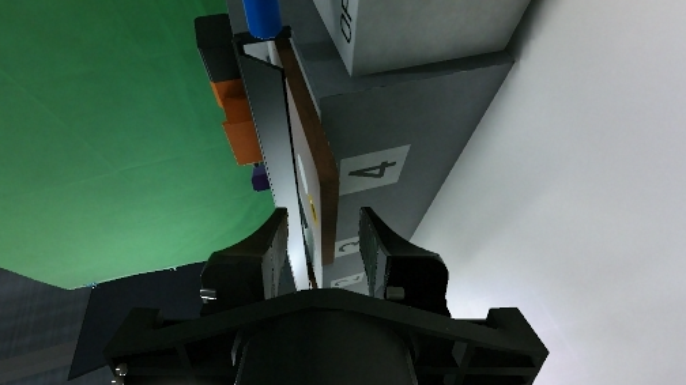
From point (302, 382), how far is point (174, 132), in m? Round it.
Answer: 0.54 m
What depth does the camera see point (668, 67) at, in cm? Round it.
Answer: 12 cm
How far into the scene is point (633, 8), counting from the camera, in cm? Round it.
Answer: 12 cm
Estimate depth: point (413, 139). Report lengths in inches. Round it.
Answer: 8 in
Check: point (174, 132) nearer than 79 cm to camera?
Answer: yes
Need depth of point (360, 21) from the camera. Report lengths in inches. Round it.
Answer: 5 in
